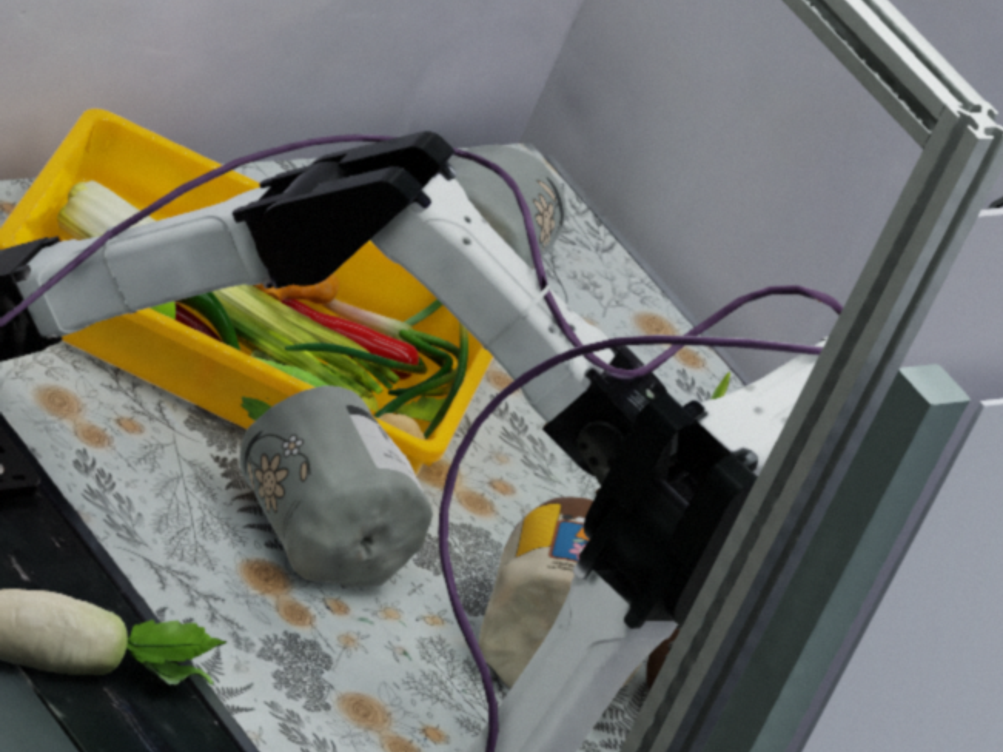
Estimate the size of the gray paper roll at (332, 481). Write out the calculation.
Actual span ≈ 15.4 cm
Edges: (287, 397), (386, 581)
Span in the image = √((386 − 287)² + (581 − 397)²) = 209 px
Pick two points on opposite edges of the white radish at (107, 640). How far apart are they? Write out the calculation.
Actual span ≈ 4.3 cm
Edges: (101, 674), (113, 613)
Span in the image = √((113 − 101)² + (674 − 613)²) = 62 px
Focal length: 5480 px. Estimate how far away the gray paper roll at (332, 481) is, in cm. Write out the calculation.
Distance from the camera = focal length × actual span / span in the image = 5480 × 15.4 / 209 = 403.8 cm
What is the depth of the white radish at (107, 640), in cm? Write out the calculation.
Distance from the camera = focal length × actual span / span in the image = 5480 × 4.3 / 62 = 380.1 cm
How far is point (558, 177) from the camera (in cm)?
464.3
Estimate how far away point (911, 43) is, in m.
2.849
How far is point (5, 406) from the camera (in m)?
4.055
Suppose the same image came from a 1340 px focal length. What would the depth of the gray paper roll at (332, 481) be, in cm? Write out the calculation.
Distance from the camera = focal length × actual span / span in the image = 1340 × 15.4 / 209 = 98.7 cm
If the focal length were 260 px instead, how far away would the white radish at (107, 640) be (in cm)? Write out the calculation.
Distance from the camera = focal length × actual span / span in the image = 260 × 4.3 / 62 = 18.0 cm
